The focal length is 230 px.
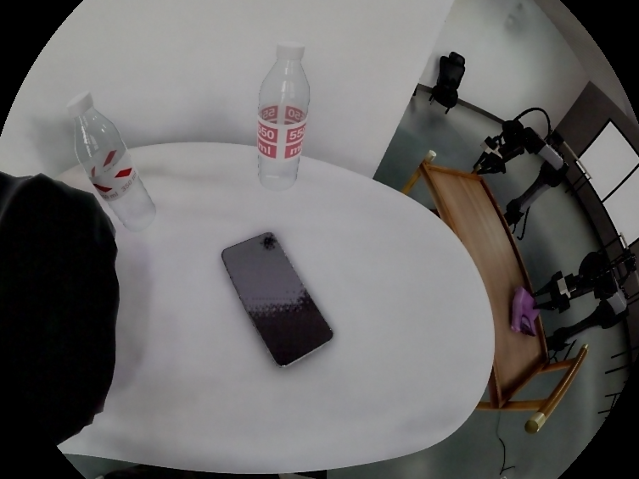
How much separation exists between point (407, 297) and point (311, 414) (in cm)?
19.7

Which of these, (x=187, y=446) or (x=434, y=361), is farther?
(x=434, y=361)

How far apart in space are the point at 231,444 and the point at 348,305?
0.22 m

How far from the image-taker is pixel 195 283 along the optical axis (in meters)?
0.26

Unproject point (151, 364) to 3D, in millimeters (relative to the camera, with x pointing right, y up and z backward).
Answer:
(-197, -147, -194)

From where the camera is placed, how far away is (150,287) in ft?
0.78

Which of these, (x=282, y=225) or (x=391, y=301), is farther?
(x=282, y=225)

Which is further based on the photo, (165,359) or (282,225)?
(282,225)

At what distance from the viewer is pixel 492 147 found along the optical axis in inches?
20.74

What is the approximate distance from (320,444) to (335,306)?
0.566 ft

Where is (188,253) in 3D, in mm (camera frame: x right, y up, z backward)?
(-173, -18, -274)

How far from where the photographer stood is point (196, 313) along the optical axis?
0.785 ft

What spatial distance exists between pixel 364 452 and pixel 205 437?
0.593 feet

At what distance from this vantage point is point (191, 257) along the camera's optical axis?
0.27 meters

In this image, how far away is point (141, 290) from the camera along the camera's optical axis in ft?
0.77

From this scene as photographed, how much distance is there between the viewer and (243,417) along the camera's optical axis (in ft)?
0.63

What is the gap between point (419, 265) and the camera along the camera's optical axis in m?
0.33
